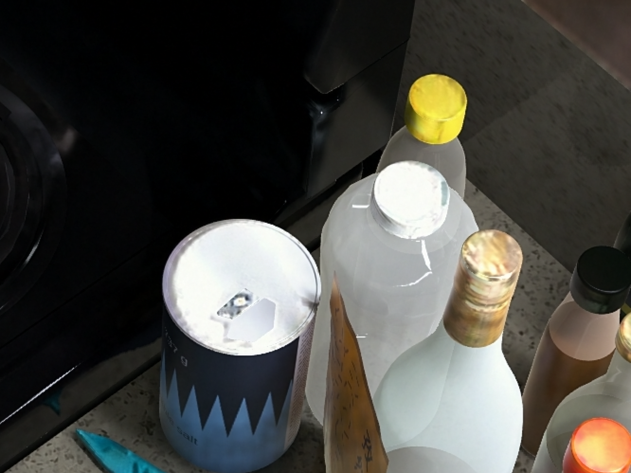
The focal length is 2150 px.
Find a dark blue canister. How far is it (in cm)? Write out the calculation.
Position in the image: (233, 311)
Endpoints: (161, 344), (311, 348)
Size in the image = sqrt((311 - 161)**2 + (348 - 344)**2) = 150 px
Actual size ~ 8.3 cm
Distance = focal length * actual size / size in the image = 2150 * 8.3 / 150 = 119.0 cm
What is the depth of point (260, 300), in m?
1.159
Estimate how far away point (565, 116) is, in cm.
125.8
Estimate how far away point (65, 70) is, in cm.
134.2
